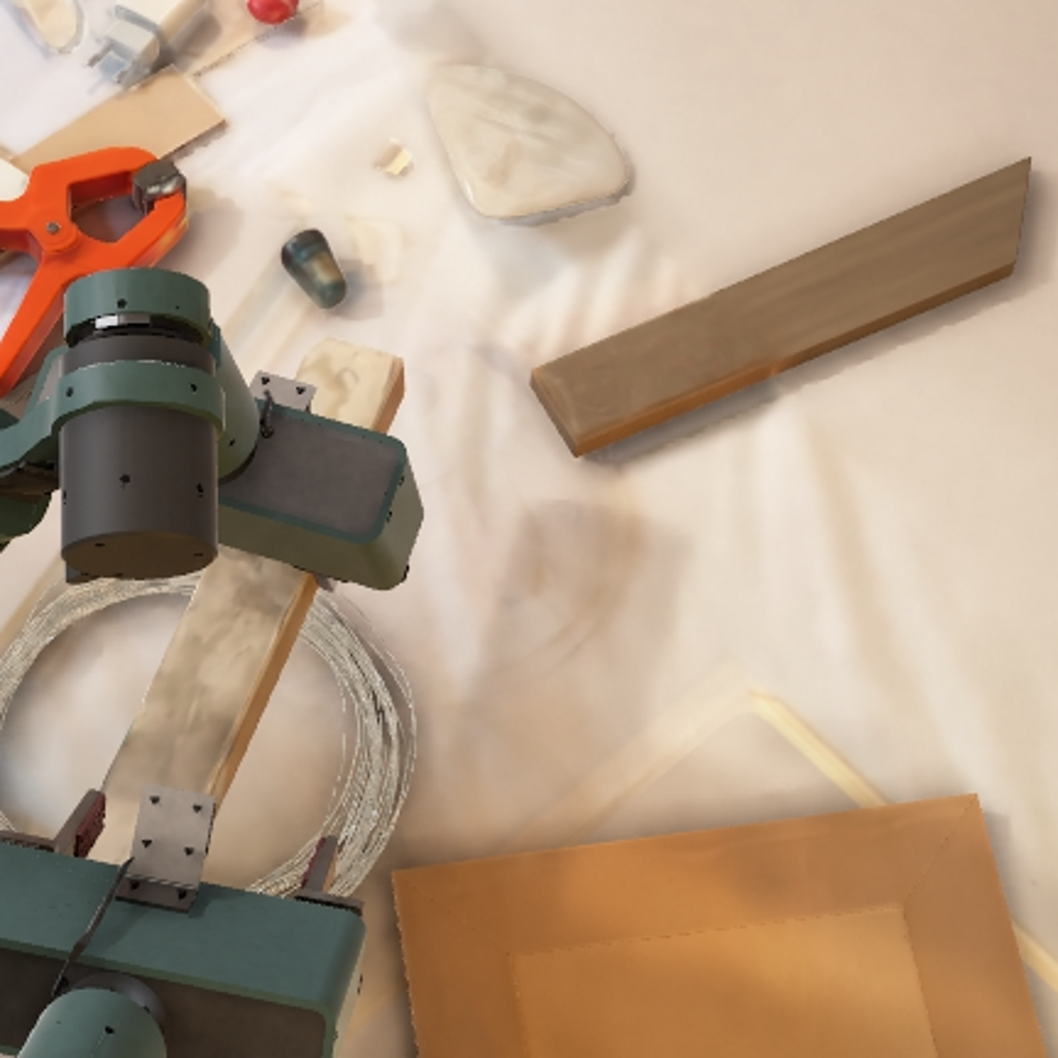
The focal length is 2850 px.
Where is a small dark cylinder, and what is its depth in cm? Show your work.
Position in the image: (307, 251)
Endpoints: (295, 235), (332, 308)
Size in the image = sqrt((332 - 295)^2 + (308 - 235)^2) = 82 px
Real size ≈ 4.1 cm
Distance from the camera = focal length * real size / size in the image = 2850 * 4.1 / 82 = 142.5 cm
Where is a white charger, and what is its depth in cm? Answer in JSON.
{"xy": [133, 37], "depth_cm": 151.4}
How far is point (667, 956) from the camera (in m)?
1.255
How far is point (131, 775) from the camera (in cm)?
119.3
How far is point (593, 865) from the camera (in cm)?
127.8
